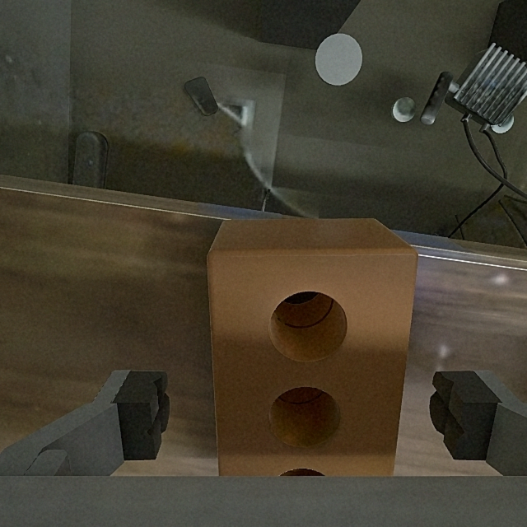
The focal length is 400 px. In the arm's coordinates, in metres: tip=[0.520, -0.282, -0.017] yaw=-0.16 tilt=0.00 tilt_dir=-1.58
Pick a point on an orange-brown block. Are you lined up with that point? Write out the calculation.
Orange-brown block: pixel (328, 396)
Where the gripper would land: (292, 338)
Gap right in the image: about 0.010 m
Gap up in the image: about -0.008 m
Image right, in the arm's axes = (cos(yaw), sin(yaw)) = (cos(-0.16), sin(-0.16)) = (0.987, -0.159)
Image up, in the arm's axes = (-sin(yaw), cos(yaw)) = (0.159, 0.987)
Move = gap right * image right + gap up * image up = 0.010 * (0.987, -0.159) + (-0.008) * (0.159, 0.987) = (0.009, -0.009) m
Target = tip + move = (0.520, -0.282) + (0.009, -0.009) = (0.529, -0.291) m
Distance to move = sqrt(0.009^2 + (-0.009)^2) = 0.013 m
Lined up (within 0.02 m)? 0.013 < 0.02, so yes
